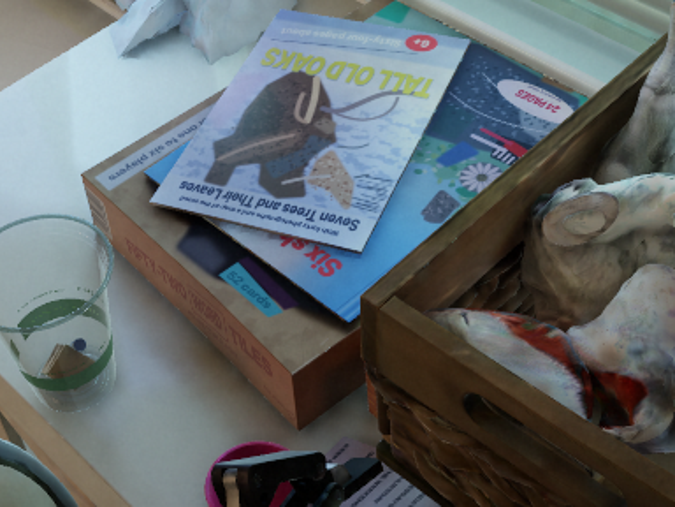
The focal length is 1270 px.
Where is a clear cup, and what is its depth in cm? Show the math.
Pixel: (48, 293)
Edges: (35, 214), (38, 397)
Size in the image = sqrt((38 - 35)**2 + (397 - 214)**2) = 183 px
Physical size ~ 11.8 cm
Depth = focal length * physical size / size in the image = 1270 * 11.8 / 183 = 81.9 cm
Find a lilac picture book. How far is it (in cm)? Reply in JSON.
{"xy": [317, 154], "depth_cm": 87.2}
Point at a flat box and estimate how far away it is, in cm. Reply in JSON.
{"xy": [292, 375], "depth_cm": 75.5}
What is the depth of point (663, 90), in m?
0.602
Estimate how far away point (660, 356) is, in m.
0.524
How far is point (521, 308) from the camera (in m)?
0.649
